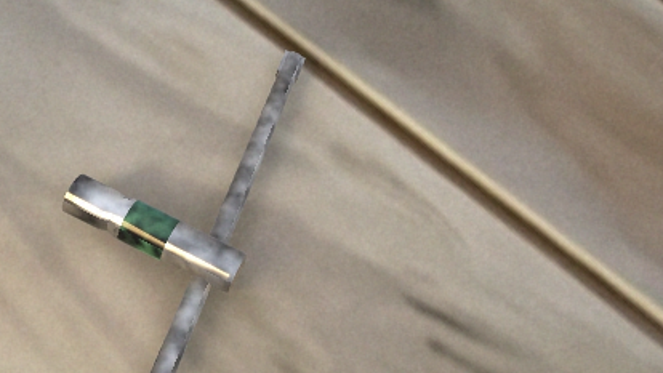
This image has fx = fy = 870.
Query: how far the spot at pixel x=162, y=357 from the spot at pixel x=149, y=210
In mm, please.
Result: 51 mm
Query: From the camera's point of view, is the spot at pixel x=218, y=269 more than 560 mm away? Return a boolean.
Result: false
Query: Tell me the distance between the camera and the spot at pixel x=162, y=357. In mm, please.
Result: 277 mm
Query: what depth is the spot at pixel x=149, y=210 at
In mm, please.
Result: 296 mm
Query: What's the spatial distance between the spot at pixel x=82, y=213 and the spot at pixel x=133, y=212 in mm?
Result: 18 mm
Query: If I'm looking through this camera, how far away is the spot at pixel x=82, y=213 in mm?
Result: 295 mm
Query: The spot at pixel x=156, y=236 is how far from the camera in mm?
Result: 292 mm
